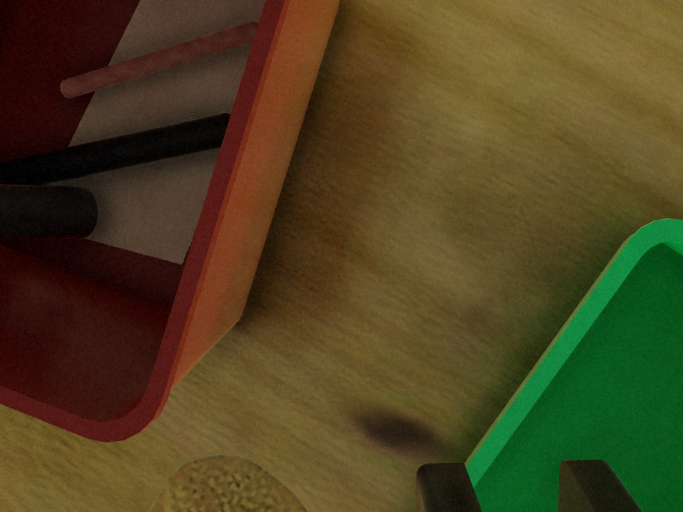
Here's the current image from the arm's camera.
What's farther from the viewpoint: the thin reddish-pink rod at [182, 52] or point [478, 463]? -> the thin reddish-pink rod at [182, 52]
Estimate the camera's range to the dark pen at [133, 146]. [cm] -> around 31.6 cm
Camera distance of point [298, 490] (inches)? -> around 12.9 in
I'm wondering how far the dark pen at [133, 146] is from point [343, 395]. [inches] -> around 3.9 in
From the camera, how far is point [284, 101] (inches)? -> around 10.7 in
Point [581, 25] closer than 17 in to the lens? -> yes
